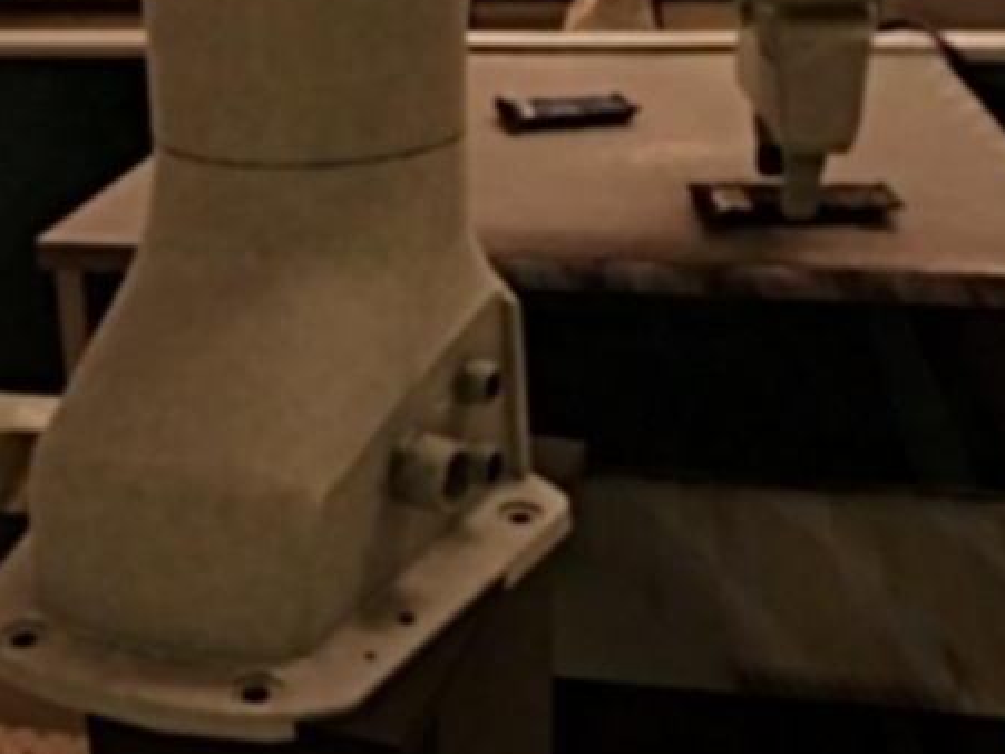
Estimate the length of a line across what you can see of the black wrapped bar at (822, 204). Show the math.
Actual size ≈ 11.7 cm
Endpoints: (693, 204), (904, 204)
Size in the image = 904 - 693 = 211 px
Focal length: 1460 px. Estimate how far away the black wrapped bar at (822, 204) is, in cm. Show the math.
Depth = focal length × actual size / size in the image = 1460 × 11.7 / 211 = 81.0 cm
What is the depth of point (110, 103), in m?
1.642
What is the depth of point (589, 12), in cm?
256.9
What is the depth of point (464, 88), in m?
0.493
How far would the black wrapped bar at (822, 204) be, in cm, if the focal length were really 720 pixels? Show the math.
Depth = focal length × actual size / size in the image = 720 × 11.7 / 211 = 39.9 cm
